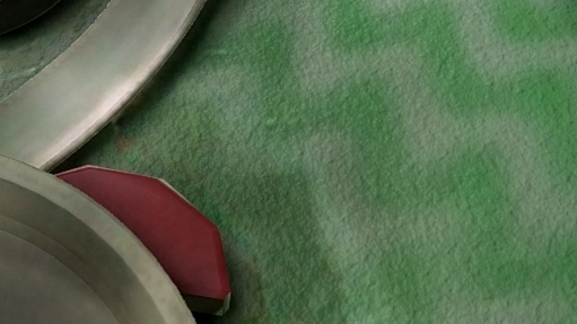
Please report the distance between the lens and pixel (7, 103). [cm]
About 28.4 cm
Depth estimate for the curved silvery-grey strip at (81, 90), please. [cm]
About 29.0 cm
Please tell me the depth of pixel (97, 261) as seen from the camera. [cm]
About 23.4 cm
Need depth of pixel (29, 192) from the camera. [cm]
About 23.4 cm
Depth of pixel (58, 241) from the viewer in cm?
About 24.0 cm
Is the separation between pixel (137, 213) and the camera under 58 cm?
Yes
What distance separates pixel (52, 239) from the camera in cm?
About 24.1 cm
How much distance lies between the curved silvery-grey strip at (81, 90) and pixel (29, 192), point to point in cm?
About 6.7 cm
